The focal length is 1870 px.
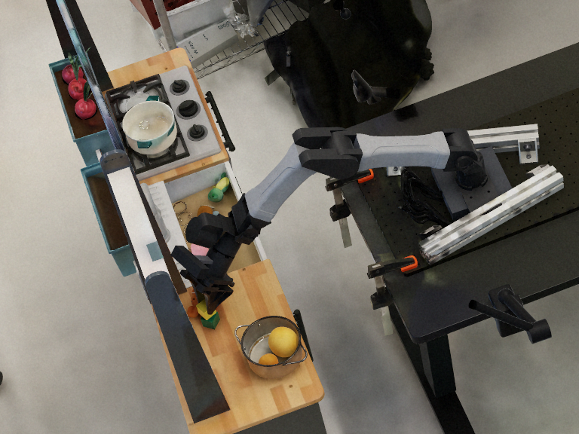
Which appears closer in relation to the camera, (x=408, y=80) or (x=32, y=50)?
(x=408, y=80)

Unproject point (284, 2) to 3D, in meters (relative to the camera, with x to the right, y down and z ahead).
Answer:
(-0.014, -0.628, 5.477)

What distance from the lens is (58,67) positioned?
14.596 ft

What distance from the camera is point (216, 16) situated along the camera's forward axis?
17.200ft

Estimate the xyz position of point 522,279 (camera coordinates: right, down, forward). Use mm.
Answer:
(484, 129, 3889)

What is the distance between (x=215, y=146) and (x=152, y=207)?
0.38 m

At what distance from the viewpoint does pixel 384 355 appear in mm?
4678

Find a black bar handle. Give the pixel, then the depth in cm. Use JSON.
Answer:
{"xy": [210, 97], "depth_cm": 460.3}

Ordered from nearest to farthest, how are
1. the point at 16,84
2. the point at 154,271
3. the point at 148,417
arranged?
the point at 154,271 → the point at 148,417 → the point at 16,84

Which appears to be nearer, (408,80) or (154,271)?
(154,271)

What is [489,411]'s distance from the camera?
4531 millimetres

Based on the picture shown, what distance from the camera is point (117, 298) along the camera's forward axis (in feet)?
16.14

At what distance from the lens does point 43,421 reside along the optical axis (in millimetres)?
4722

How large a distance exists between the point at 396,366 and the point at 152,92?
2.985 feet

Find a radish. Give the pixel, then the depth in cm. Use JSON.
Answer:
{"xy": [74, 91], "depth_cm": 438.1}

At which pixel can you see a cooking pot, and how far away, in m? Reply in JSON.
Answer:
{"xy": [137, 139], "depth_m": 4.349}

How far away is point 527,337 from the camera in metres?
4.64

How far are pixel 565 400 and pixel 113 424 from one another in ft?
3.69

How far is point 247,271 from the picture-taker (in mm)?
4187

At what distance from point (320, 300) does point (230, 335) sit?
75.4 cm
